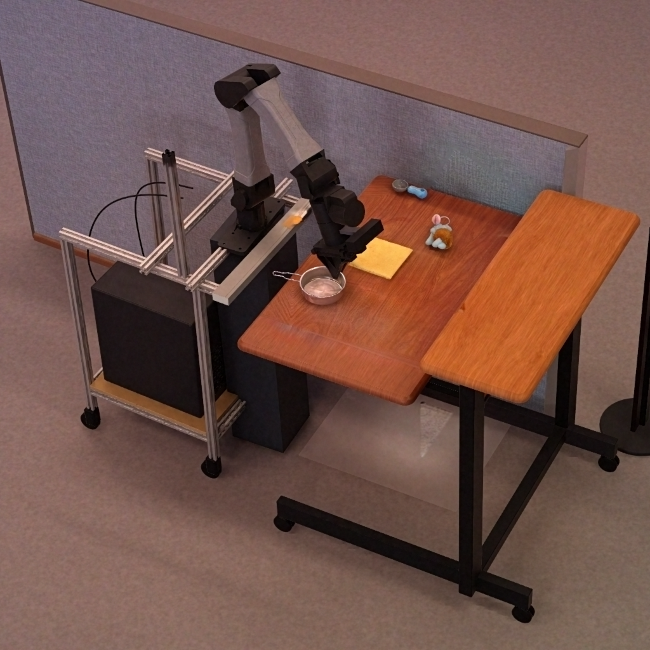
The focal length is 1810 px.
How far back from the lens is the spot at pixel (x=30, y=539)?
approximately 4.2 m
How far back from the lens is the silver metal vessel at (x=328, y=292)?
approximately 3.8 m
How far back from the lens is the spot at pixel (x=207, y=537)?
approximately 4.2 m
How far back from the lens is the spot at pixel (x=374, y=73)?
approximately 4.0 m
